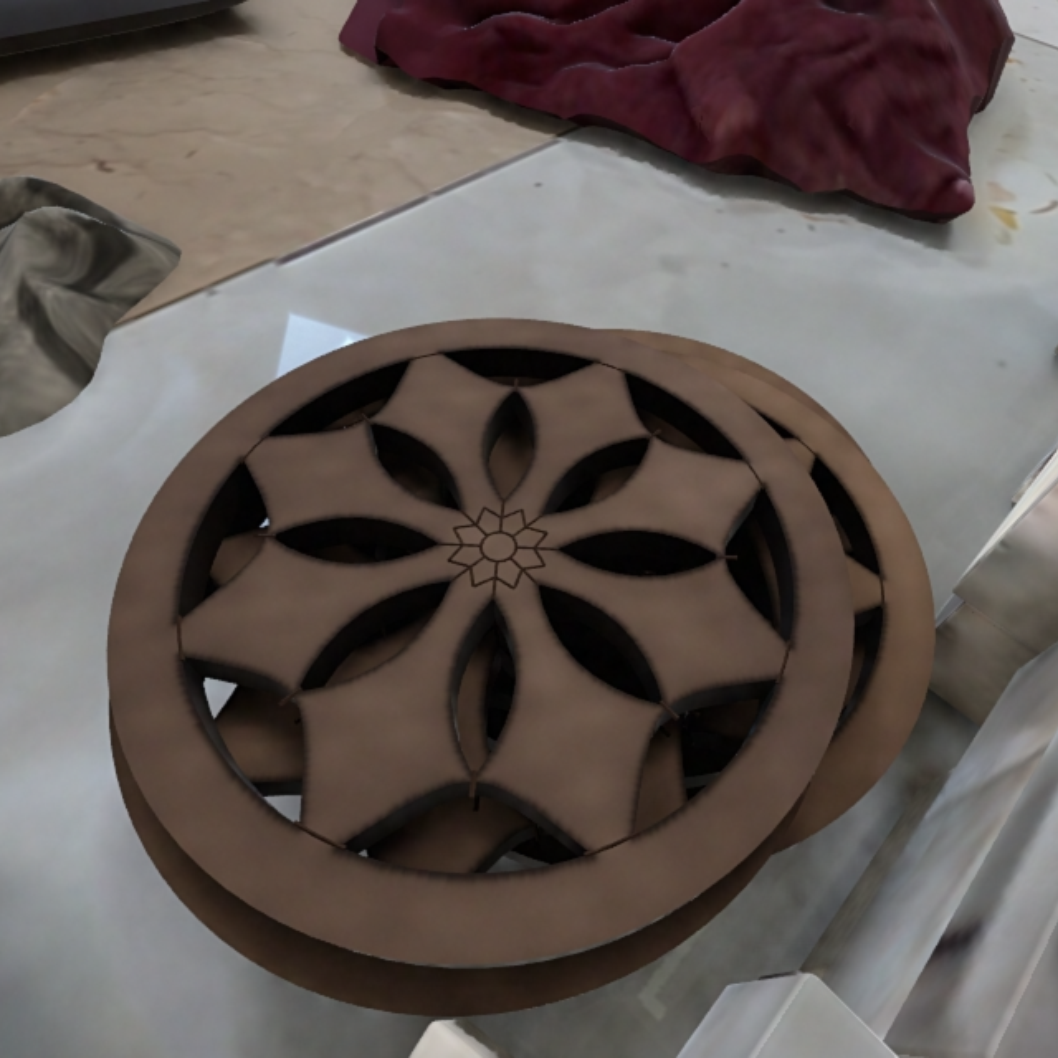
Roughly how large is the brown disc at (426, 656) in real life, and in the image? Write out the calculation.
Physical size ~ 13.0 cm
Opposite edges: (117, 733), (844, 552)
Size in pixels = sqrt((844 - 117)**2 + (733 - 552)**2) = 749 px
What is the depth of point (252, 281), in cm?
27.4
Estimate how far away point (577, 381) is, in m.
0.160
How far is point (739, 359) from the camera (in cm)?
20.9
